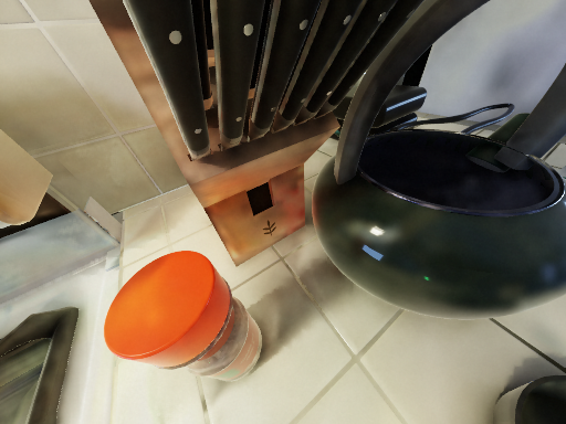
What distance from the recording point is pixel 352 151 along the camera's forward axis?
0.430 feet

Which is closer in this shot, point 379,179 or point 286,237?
point 286,237

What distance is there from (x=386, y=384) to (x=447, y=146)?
0.252 metres

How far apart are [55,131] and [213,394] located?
0.350 metres

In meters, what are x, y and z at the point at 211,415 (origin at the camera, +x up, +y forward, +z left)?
(-0.145, 0.125, 0.051)

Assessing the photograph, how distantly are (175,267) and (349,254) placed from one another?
4.62 inches

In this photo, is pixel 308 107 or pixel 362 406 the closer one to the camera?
pixel 308 107

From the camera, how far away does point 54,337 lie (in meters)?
0.177

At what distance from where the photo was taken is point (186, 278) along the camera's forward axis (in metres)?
0.078

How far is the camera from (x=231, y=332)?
0.334 feet

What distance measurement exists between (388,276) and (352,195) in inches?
2.47

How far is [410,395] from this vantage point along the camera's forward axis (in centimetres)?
12.3

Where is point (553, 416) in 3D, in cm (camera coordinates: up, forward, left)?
(-12.3, 10.6, -16.3)

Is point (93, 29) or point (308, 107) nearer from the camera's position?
point (308, 107)

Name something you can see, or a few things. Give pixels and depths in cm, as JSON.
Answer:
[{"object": "spice jar", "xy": [226, 362], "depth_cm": 10.1}, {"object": "kitchen knife", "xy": [236, 48], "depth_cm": 4.3}, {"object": "grate", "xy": [43, 412], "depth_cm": 13.8}]

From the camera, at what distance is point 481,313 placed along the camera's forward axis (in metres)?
0.111

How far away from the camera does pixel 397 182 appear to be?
0.268 meters

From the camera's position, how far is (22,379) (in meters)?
0.184
